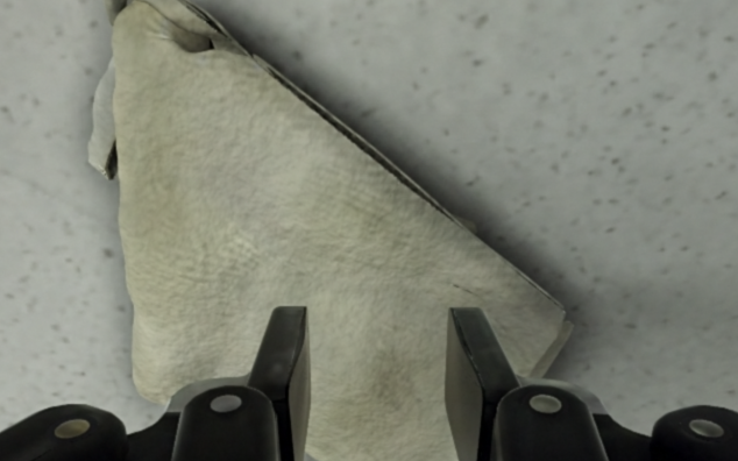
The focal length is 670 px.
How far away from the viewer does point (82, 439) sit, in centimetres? 7.9 centimetres.
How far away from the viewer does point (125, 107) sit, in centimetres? 16.3 centimetres.
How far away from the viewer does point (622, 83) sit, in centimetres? 18.7 centimetres.
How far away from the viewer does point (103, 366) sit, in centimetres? 20.8 centimetres.
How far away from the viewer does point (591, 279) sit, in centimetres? 20.1 centimetres.
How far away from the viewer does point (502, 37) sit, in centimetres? 18.5 centimetres.
